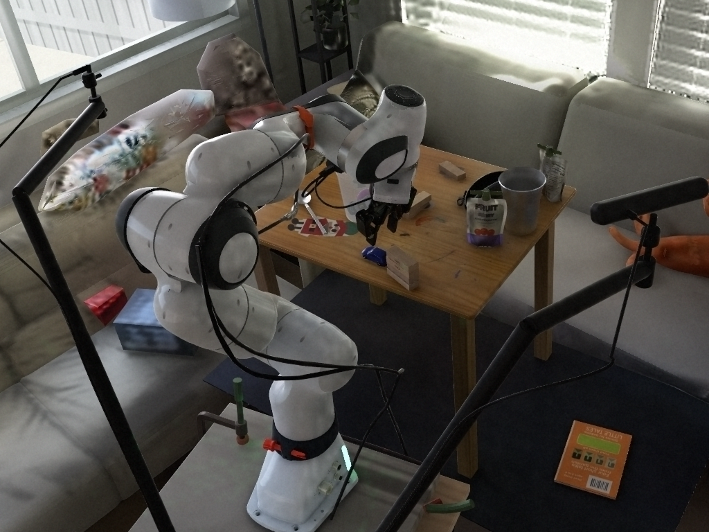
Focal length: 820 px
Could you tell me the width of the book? 0.14 m
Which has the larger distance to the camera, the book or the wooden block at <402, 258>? The book
